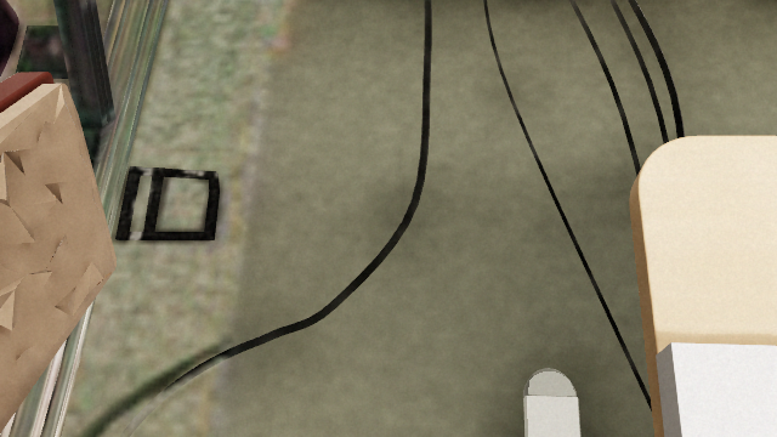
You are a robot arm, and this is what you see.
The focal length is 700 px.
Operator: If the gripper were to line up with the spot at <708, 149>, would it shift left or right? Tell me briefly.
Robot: Confirmed: right.
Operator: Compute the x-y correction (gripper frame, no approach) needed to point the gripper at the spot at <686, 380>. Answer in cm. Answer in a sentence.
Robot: The gripper should go 9.0 cm right and 13.8 cm down.
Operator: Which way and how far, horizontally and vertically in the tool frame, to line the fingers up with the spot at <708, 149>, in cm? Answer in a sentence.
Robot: It's 11.9 cm right and 9.3 cm down.
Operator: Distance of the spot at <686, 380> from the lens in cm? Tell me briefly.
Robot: Around 24.1 cm.
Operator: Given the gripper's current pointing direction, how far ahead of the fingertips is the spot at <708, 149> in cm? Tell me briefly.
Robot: 21.6 cm ahead.
